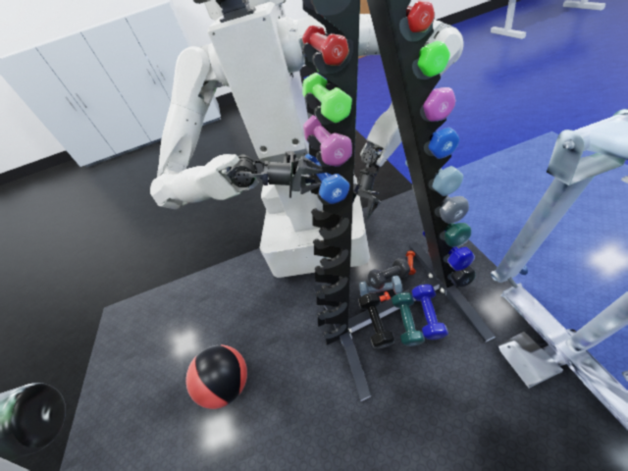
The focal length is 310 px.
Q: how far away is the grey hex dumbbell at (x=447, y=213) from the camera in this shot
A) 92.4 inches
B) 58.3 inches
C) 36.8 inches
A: C
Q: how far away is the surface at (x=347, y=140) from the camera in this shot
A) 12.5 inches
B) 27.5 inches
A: B
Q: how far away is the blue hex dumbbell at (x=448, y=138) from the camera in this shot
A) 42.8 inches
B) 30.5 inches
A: B
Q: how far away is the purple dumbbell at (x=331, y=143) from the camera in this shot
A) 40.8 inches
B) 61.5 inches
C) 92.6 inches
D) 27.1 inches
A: D
